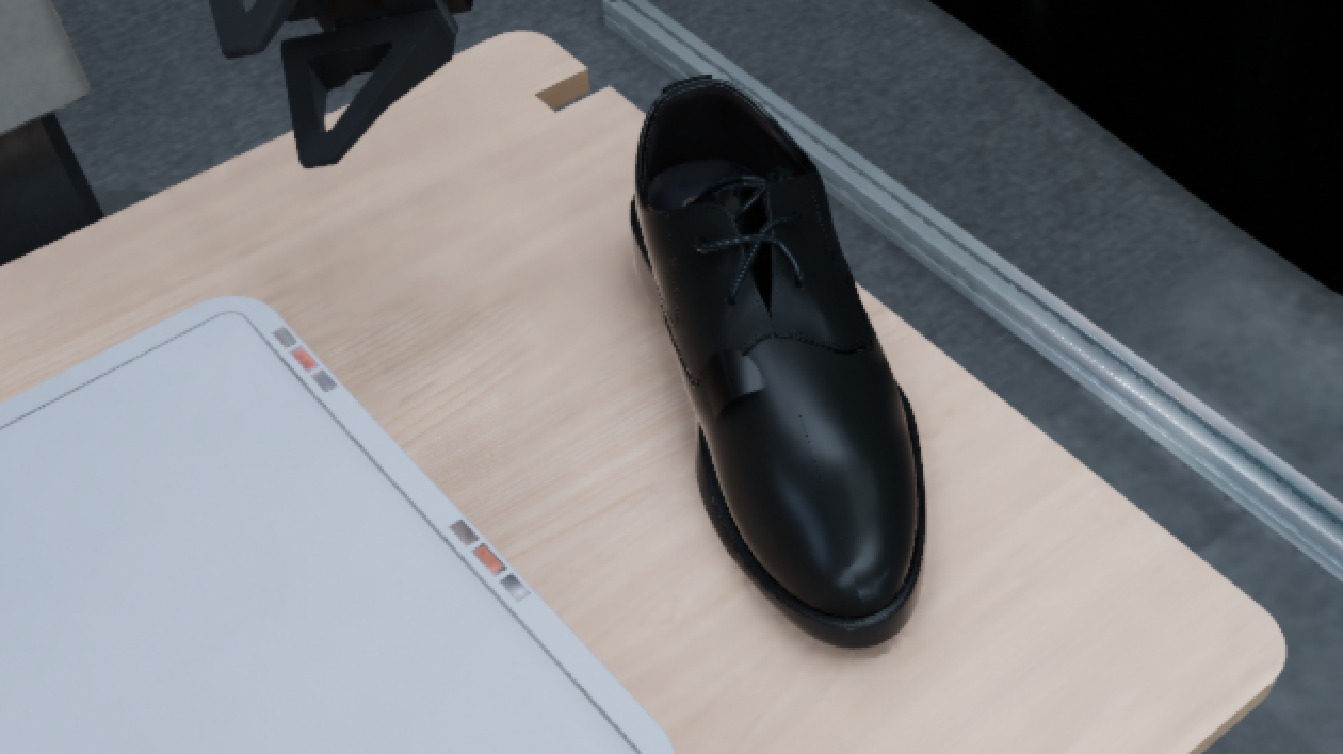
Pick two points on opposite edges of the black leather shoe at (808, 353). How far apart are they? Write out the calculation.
Actual size ≈ 9.0 cm
Edges: (686, 389), (876, 334)
Size in pixels = √((876 − 686)² + (389 − 334)²) = 198 px
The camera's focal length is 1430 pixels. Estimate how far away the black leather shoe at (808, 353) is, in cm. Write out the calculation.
Depth = focal length × actual size ÷ size in pixels = 1430 × 9.0 ÷ 198 = 65.0 cm
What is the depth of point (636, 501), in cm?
66.1
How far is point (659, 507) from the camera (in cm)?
65.8
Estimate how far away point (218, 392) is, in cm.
47.4
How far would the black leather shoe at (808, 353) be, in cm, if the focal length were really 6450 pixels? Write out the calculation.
Depth = focal length × actual size ÷ size in pixels = 6450 × 9.0 ÷ 198 = 293.2 cm
